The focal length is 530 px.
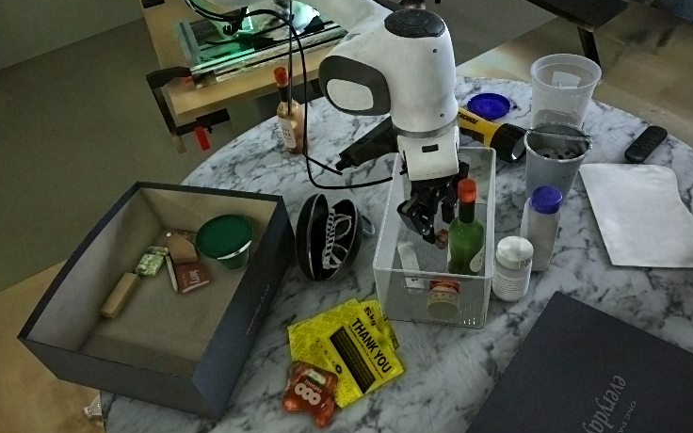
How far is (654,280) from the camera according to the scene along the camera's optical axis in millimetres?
759

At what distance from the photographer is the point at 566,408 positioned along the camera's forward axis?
2.035 feet

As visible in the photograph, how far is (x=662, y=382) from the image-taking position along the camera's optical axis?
24.59 inches

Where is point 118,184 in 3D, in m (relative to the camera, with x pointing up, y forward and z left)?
(0.132, 2.215, 0.956)

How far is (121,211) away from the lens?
0.87 m

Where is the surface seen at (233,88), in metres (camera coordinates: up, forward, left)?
(0.284, 1.162, 0.248)

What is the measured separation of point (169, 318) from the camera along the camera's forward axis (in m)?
0.82

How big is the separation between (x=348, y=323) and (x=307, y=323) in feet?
0.20

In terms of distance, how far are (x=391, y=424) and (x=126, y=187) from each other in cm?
184.9

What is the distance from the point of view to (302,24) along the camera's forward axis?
1198mm

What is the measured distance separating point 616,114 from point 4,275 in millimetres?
2039

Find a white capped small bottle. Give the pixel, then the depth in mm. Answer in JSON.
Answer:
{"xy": [508, 286], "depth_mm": 737}

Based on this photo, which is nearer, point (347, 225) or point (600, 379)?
point (600, 379)

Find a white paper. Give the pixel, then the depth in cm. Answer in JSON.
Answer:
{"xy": [643, 216], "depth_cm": 83.9}

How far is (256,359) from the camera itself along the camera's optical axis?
2.483 ft

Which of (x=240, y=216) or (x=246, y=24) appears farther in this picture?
(x=246, y=24)

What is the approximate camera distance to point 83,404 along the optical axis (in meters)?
1.54

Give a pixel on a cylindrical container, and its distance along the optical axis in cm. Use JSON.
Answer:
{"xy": [578, 147], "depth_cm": 83.1}

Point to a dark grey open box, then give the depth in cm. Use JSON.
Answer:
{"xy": [166, 346], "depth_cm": 78.8}

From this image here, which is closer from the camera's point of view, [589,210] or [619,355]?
[619,355]

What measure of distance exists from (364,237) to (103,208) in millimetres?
1595

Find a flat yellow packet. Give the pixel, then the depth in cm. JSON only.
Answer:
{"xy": [372, 345], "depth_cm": 74.4}
